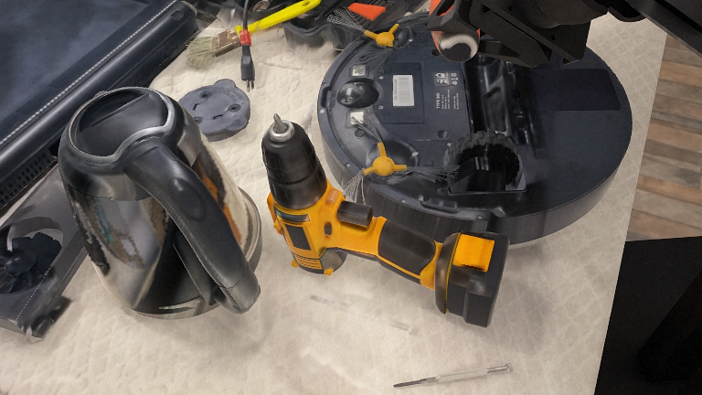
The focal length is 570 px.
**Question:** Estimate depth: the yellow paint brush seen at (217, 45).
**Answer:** 77.5 centimeters.

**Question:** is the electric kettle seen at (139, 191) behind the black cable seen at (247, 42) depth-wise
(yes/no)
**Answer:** No.

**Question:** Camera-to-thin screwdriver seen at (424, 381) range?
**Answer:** 48.3 centimeters.

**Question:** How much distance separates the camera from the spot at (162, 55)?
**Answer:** 76.3 centimeters.

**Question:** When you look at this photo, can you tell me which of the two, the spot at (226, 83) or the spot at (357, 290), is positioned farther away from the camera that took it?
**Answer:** The spot at (226, 83).

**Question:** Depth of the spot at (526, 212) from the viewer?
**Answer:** 52.5 centimeters.

